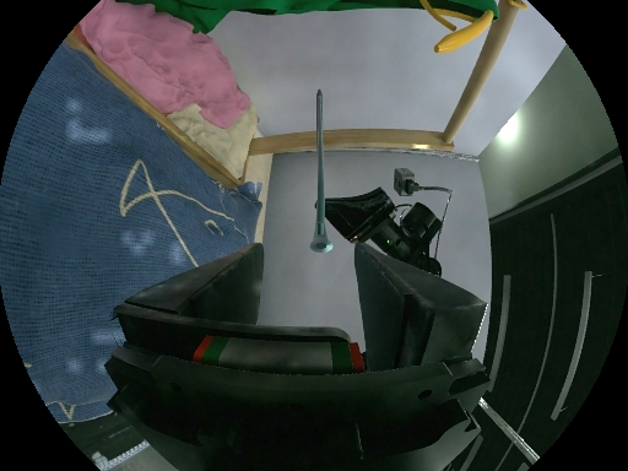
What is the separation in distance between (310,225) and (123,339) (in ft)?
2.441

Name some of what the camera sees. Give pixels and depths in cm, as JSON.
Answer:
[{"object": "yellow hanger", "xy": [447, 45], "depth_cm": 7.4}, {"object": "teal plastic clothes hanger", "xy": [320, 233], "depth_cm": 17.4}, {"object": "beige cloth", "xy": [232, 146], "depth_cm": 43.0}]

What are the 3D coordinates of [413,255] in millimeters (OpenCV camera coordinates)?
(198, 40, 401)

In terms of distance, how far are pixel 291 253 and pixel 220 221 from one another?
583 mm

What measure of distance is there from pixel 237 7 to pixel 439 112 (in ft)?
2.315

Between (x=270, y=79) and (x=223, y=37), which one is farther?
(x=270, y=79)

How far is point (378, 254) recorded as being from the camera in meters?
0.092

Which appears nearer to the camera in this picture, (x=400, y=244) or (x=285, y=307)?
(x=400, y=244)

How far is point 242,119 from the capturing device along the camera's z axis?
444 millimetres

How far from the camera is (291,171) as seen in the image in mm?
892

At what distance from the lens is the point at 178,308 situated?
0.043 m

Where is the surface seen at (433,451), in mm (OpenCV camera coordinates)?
(23, 41, 22)

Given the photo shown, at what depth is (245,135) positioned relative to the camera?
0.464 metres

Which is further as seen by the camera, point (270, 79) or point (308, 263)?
point (308, 263)

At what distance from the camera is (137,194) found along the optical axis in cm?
12.7

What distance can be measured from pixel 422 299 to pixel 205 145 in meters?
0.437

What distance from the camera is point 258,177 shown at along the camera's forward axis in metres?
0.730

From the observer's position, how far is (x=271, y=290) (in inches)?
32.29
